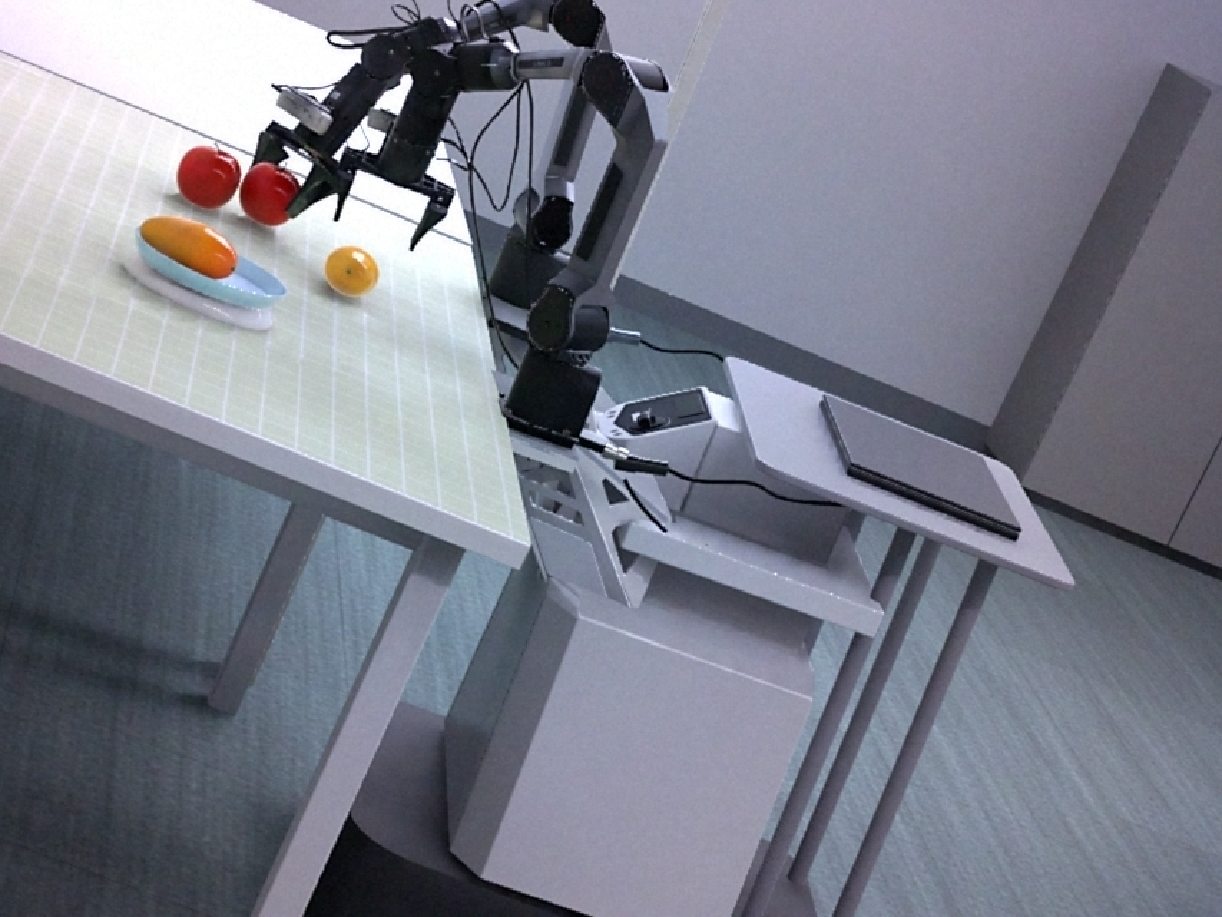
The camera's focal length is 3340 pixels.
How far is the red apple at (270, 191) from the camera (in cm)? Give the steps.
Physical span ≈ 7.9 cm
Edge pixels: (270, 163), (270, 226)
Apparent span = 226 − 163 = 63 px
Depth = focal length × physical span / apparent span = 3340 × 7.9 / 63 = 418.8 cm
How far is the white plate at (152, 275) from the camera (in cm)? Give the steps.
Physical span ≈ 18.0 cm
Edge pixels: (124, 265), (274, 324)
Apparent span = √((274 − 124)² + (324 − 265)²) = 161 px
Depth = focal length × physical span / apparent span = 3340 × 18.0 / 161 = 373.4 cm
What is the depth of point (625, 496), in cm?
404.2
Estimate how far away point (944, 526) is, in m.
4.01
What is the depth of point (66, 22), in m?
5.09
